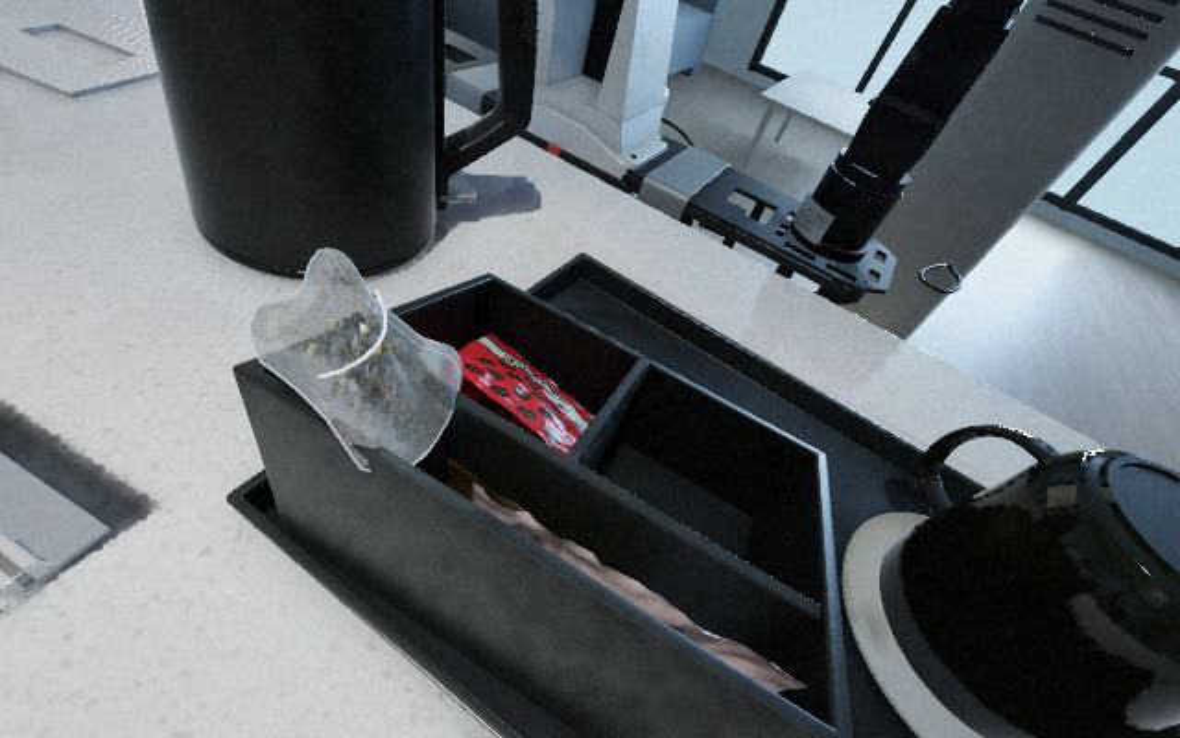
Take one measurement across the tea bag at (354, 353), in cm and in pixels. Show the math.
Real size ~ 5.1 cm
Edge pixels: (296, 291), (436, 441)
Size in pixels = sqrt((436 - 296)**2 + (441 - 291)**2) = 205 px
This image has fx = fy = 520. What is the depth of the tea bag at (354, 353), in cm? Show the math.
Distance = focal length * real size / size in pixels = 520 * 5.1 / 205 = 12.9 cm
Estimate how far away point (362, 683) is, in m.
0.17
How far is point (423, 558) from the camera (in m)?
0.14
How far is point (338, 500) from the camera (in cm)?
14.4
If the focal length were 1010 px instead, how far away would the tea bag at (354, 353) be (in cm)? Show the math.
Distance = focal length * real size / size in pixels = 1010 * 5.1 / 205 = 25.1 cm
